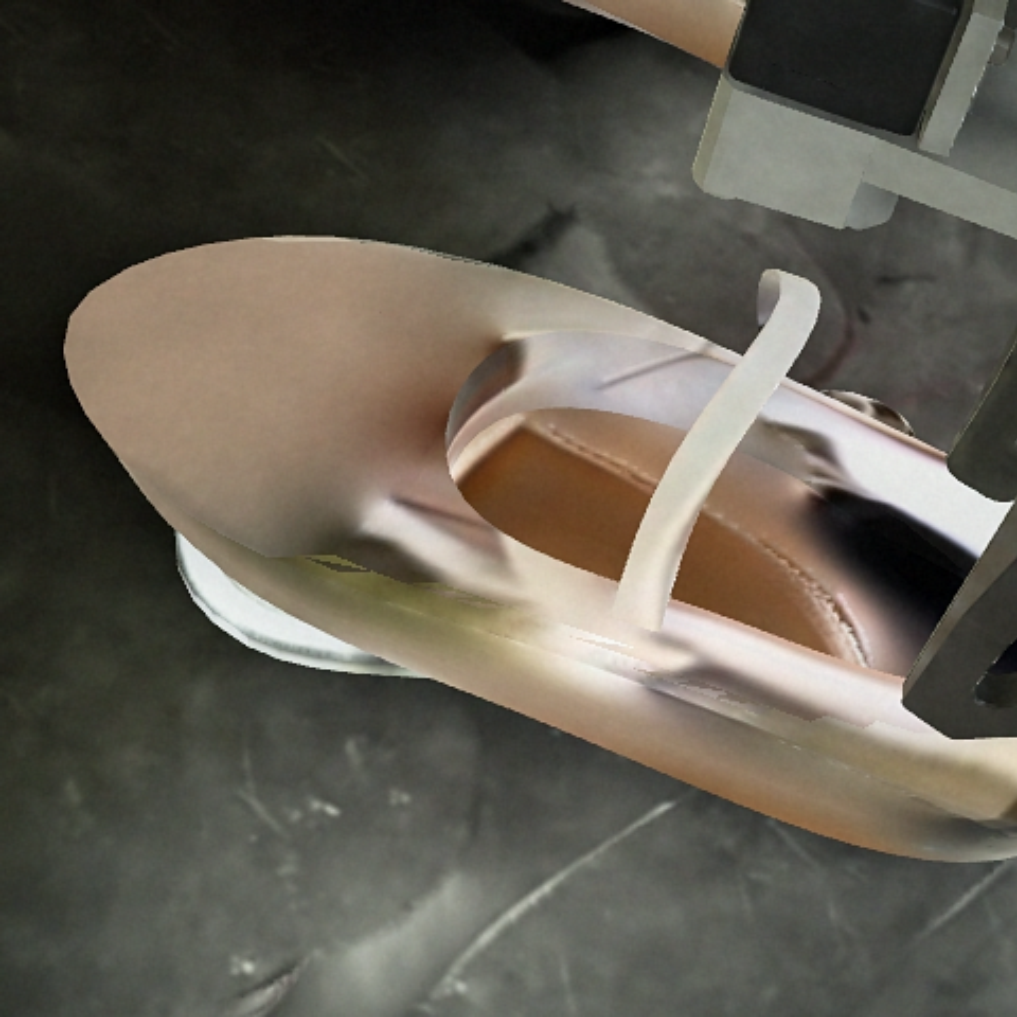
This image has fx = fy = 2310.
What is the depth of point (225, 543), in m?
0.50
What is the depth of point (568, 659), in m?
0.48
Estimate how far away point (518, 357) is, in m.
0.52
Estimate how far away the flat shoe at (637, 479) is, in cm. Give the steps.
Actual span: about 9.2 cm
Edge pixels: (540, 720), (696, 336)
Span in the image = sqrt((696 - 540)^2 + (720 - 336)^2) = 414 px
Depth = focal length * actual span / span in the image = 2310 * 9.2 / 414 = 51.3 cm
